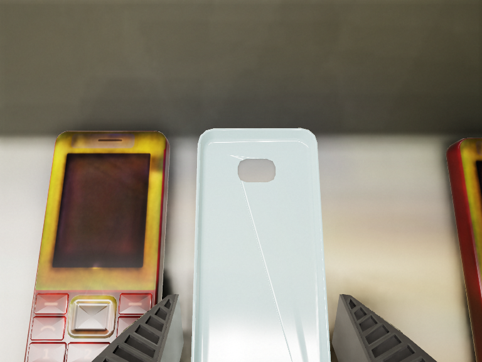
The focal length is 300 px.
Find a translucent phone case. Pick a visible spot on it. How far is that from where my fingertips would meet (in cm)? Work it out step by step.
Where the fingertips would meet: at (257, 308), depth ≈ 13.1 cm
Translucent phone case: at (253, 264), depth ≈ 14.7 cm
Ahead = object depth − fingertip depth = 14.7 − 13.1 = 1.6 cm
Right of the fingertips ≈ -0.1 cm
Down from the fingertips ≈ -1.5 cm
Total distance = √(ahead² + right² + down²) = √(1.6² + (-0.1)² + (-1.5)²) = 2.2 cm
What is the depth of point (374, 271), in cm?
14.7
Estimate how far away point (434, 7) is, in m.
0.18
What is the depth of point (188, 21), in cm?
17.9
